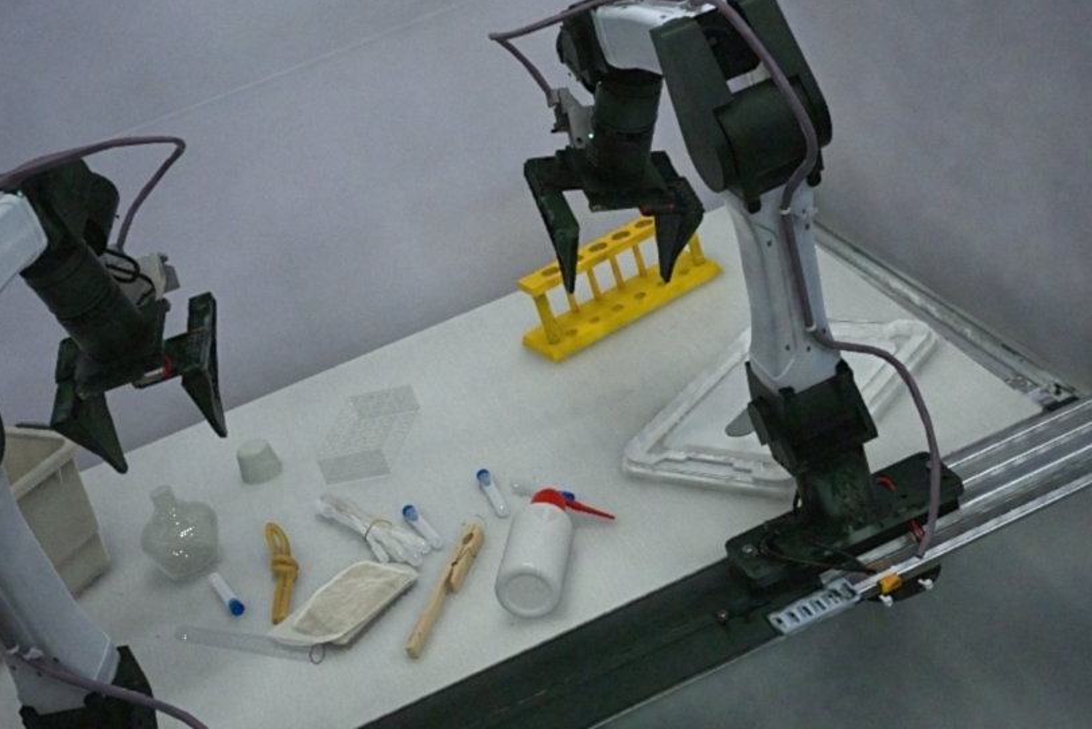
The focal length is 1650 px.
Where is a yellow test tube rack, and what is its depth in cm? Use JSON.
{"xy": [616, 306], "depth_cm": 189.1}
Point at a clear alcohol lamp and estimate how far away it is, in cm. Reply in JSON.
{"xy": [177, 541], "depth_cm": 160.5}
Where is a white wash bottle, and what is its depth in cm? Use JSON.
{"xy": [525, 562], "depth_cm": 138.0}
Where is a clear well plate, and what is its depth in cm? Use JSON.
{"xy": [362, 458], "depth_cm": 170.6}
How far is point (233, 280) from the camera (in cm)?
197.1
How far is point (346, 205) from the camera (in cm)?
198.7
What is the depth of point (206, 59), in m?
1.88
